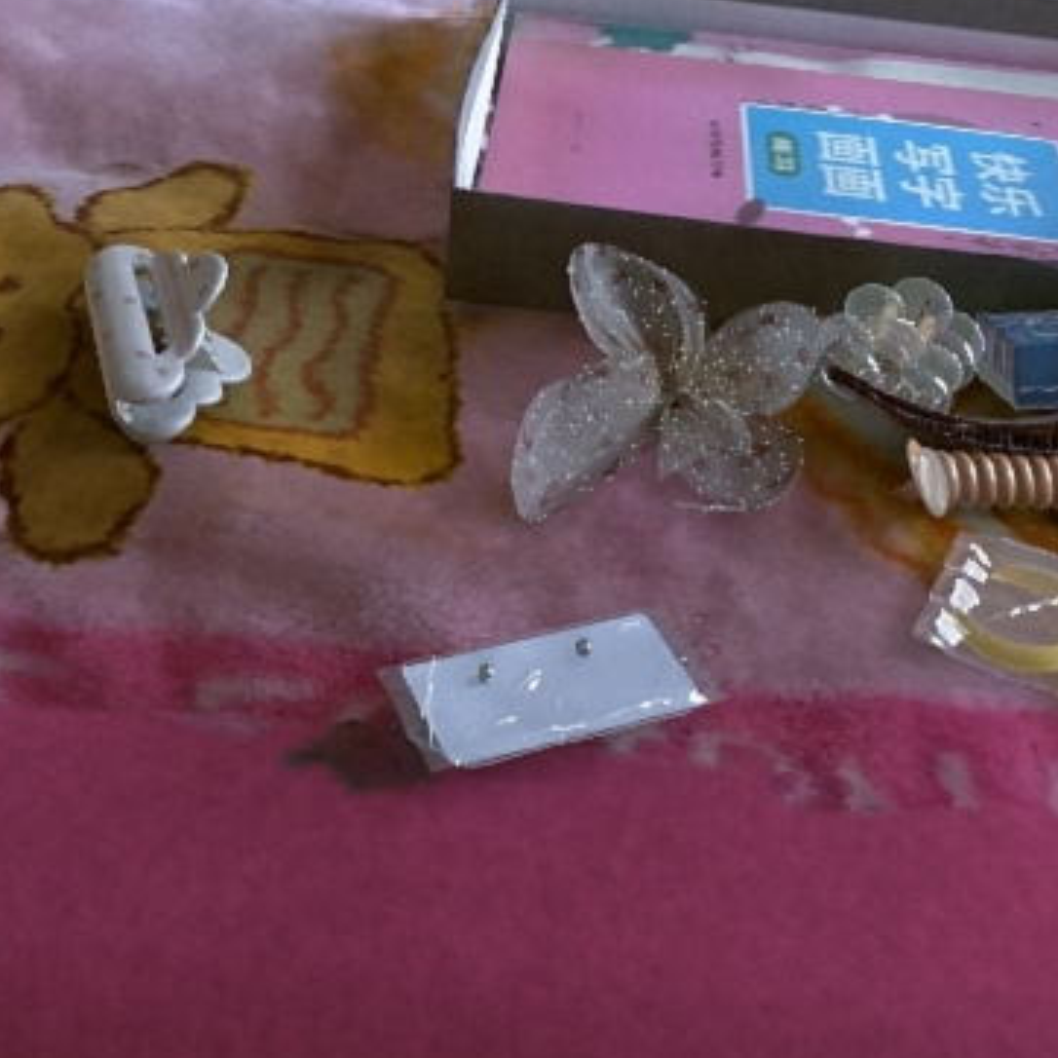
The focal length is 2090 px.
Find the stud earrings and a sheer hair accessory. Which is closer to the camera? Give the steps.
Stud earrings: pixel (454, 699), depth: about 50.5 cm
Sheer hair accessory: pixel (726, 434), depth: about 61.2 cm
Depths: 50.5 < 61.2
Closer to the camera: stud earrings
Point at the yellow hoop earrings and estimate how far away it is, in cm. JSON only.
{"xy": [1039, 615], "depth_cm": 56.5}
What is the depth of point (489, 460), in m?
0.61
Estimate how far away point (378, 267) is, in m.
0.70
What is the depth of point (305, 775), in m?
0.50
